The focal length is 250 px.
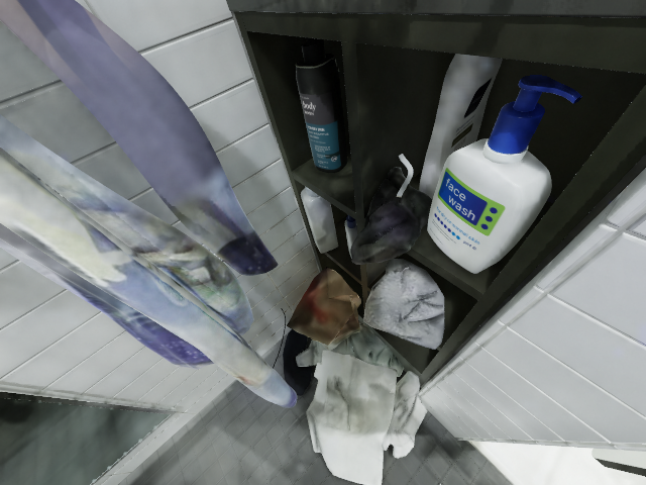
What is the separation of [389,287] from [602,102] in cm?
38.5

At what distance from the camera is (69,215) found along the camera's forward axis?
21.5 centimetres

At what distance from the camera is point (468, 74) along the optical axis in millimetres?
250

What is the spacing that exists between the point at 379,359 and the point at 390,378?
5.8 cm

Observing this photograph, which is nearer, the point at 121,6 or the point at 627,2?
the point at 627,2

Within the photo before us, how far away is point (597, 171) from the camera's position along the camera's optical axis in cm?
15.0

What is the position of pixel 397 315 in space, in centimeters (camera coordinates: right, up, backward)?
(15.0, -14.8, -49.5)

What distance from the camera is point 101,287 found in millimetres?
247

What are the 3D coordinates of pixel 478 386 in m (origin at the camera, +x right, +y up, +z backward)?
(0.240, -0.222, -0.378)

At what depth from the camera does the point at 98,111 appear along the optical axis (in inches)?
9.74

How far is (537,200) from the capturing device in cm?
21.7

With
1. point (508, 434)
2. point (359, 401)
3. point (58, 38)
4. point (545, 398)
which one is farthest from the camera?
point (359, 401)

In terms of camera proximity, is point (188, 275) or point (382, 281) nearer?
point (188, 275)

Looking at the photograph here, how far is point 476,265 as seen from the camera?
29.2 cm

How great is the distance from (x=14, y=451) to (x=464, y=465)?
39.36 inches

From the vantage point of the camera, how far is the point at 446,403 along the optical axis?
0.557 m

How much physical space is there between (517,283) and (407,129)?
9.28 inches

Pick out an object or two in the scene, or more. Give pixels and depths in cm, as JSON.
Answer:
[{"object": "grey cloth", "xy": [405, 310], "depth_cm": 48.4}, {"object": "dark bottle", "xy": [319, 105], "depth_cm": 37.9}, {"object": "pale green cloth", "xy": [383, 355], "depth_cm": 76.5}, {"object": "white crumpled sheet", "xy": [346, 441], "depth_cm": 68.6}, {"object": "printed towel", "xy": [198, 329], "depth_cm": 33.6}, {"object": "brown paper bag", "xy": [318, 318], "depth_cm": 65.3}]
